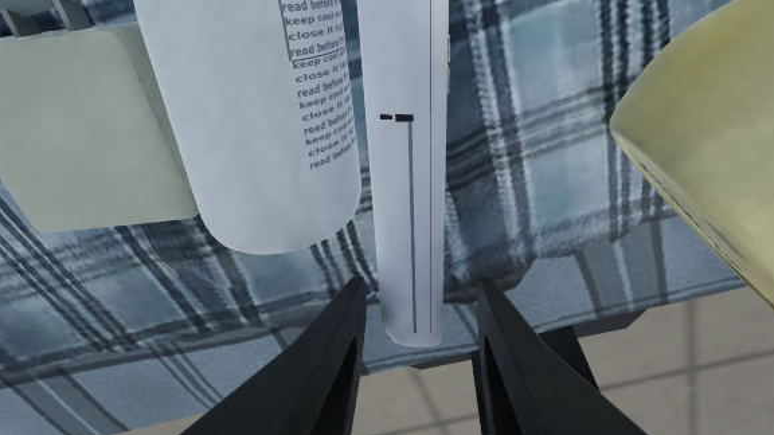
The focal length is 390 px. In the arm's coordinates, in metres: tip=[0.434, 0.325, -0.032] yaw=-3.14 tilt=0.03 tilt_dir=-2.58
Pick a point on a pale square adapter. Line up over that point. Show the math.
Pale square adapter: pixel (69, 130)
Spot straight below the gripper: (421, 232)
Offset right in the picture ≈ -0.083 m
Offset up in the picture ≈ 0.046 m
Picture right, in the arm's axes = (cos(yaw), sin(yaw)) = (cos(-3.14), sin(-3.14)) = (-1.000, -0.002)
Picture up, in the arm's axes = (-sin(yaw), cos(yaw)) = (0.002, -1.000)
Move = offset right × picture right + offset up × picture up = -0.083 × (-1.000, -0.002) + 0.046 × (0.002, -1.000) = (0.083, -0.046) m
Goal = tip + move = (0.434, 0.325) + (0.083, -0.046) = (0.517, 0.279) m
Distance to move = √(0.083² + (-0.046)²) = 0.095 m
Lined up before the move (within 0.02 m)? 0.095 ≥ 0.02, so no
